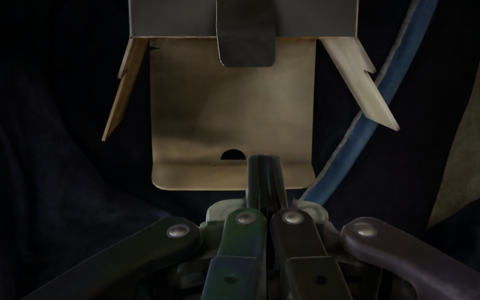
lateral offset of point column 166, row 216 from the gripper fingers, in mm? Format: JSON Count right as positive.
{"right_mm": -45}
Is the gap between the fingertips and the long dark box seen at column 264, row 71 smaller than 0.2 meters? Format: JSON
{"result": true}
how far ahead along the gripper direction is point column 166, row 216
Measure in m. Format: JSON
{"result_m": 0.066}
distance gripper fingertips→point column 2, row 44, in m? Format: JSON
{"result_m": 0.148}
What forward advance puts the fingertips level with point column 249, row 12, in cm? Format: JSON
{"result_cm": 3.3}
